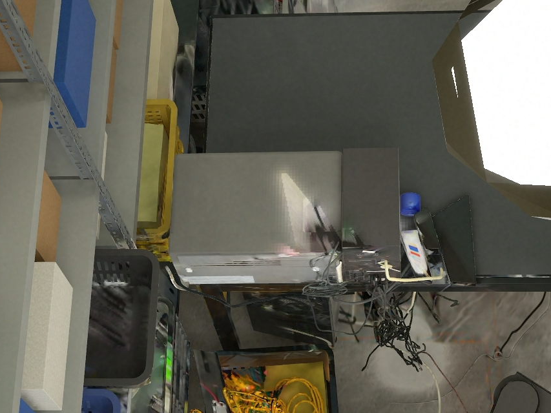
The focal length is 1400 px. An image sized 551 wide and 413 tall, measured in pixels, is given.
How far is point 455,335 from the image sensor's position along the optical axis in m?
3.778

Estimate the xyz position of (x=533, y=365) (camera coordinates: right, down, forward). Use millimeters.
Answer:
(685, 423, 3727)

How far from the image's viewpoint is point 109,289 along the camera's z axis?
3041mm

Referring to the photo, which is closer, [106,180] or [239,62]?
[106,180]

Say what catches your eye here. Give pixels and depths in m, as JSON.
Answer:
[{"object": "dark grey box", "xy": [373, 193], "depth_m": 2.925}, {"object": "white container", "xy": [416, 249], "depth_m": 3.081}, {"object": "dark angular panel", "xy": [451, 217], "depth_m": 3.118}]

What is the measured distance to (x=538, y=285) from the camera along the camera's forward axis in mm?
3069

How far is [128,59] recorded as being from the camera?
324.5 cm

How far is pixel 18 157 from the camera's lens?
2.302 m

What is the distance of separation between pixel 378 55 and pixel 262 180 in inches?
20.66

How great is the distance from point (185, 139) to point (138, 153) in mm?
533

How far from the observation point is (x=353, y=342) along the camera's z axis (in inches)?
149.51

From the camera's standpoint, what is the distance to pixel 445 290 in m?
3.117

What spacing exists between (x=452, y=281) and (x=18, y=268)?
3.786 ft

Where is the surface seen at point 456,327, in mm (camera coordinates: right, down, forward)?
(488, 327, 3787)

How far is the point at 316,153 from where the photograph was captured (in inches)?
117.79

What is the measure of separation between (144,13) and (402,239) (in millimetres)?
810

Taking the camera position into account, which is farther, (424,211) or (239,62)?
(239,62)

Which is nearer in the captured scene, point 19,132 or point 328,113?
point 19,132
